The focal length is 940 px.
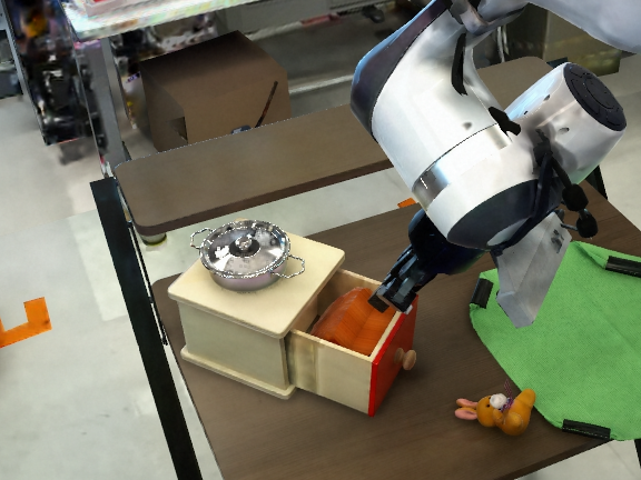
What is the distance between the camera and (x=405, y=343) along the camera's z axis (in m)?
1.060

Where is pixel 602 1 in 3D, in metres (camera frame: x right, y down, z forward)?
(0.166, -0.140, 0.551)

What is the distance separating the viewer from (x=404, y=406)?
40.81 inches

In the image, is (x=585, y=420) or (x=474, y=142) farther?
(x=585, y=420)

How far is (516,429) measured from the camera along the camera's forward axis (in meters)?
0.971

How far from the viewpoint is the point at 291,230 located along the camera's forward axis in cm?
242.2

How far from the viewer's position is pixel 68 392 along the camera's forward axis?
6.693ft

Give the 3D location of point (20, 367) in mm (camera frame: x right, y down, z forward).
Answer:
(-674, 287, 2109)

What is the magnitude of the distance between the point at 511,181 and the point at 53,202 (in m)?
2.088

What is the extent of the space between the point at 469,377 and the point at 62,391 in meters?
1.234

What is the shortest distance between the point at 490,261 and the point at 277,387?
1.119 feet

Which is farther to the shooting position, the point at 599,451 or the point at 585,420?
the point at 599,451

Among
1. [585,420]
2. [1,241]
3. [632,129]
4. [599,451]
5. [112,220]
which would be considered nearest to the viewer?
[585,420]

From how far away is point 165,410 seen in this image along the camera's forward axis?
120.7 centimetres

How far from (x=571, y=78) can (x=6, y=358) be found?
5.649ft

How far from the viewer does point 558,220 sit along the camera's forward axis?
0.913m

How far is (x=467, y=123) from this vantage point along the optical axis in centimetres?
70.1
